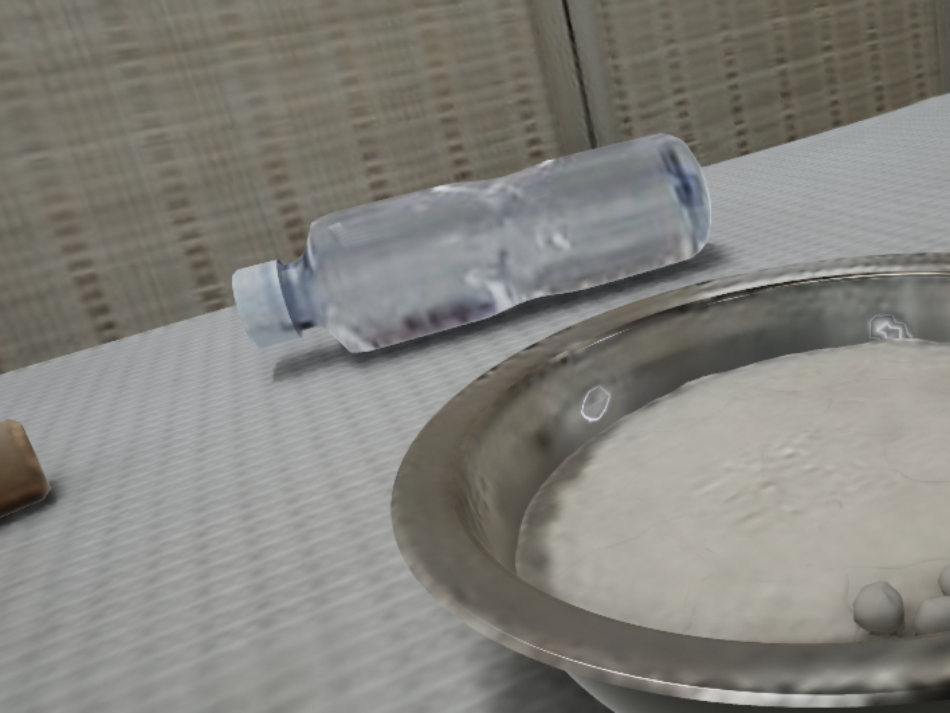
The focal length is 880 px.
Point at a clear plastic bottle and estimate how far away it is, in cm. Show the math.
Location: (621, 231)
Edges: (283, 298), (708, 192)
Apparent size = sqrt((708 - 283)^2 + (298 - 192)^2) = 438 px
Real size ≈ 16.5 cm
Distance from the camera = focal length * real size / apparent size = 880 * 16.5 / 438 = 33.2 cm
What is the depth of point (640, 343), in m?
0.195
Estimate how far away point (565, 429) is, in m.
0.182
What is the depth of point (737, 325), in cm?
20.1
